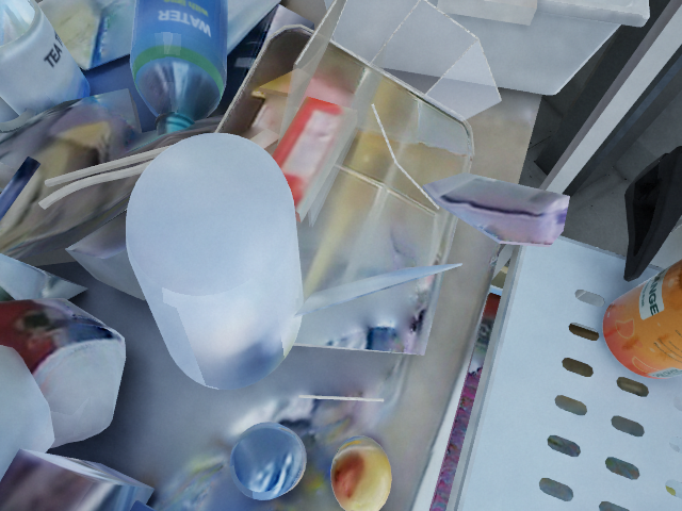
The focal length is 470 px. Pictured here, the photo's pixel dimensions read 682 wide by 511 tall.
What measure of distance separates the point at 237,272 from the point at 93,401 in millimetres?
171

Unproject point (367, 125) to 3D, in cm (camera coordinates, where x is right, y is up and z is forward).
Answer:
(2.0, 10.3, 36.6)

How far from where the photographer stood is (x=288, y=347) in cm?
27.6

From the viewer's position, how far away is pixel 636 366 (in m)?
0.32

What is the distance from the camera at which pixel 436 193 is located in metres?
0.30

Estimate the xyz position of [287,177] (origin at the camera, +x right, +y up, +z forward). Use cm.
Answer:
(-3.7, 5.3, 31.7)

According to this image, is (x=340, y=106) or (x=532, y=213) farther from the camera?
(x=340, y=106)

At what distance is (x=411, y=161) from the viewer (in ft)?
1.21

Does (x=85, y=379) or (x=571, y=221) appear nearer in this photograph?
(x=85, y=379)

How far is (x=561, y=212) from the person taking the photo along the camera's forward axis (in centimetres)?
24.9

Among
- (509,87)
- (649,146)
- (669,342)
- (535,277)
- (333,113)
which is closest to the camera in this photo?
(669,342)

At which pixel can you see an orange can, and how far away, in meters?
(678, 335), 0.271 meters

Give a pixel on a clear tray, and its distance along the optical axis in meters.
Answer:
(363,28), 0.342 meters

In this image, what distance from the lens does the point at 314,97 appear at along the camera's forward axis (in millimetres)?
360

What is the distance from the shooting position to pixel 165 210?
0.713ft

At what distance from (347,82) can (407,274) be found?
175 millimetres

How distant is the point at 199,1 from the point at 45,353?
31.1 cm

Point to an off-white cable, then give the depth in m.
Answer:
(97, 178), 0.304 m

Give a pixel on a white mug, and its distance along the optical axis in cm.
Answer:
(47, 71), 41.8 cm

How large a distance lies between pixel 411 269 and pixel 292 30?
22.1 centimetres

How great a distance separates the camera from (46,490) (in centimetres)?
24.0
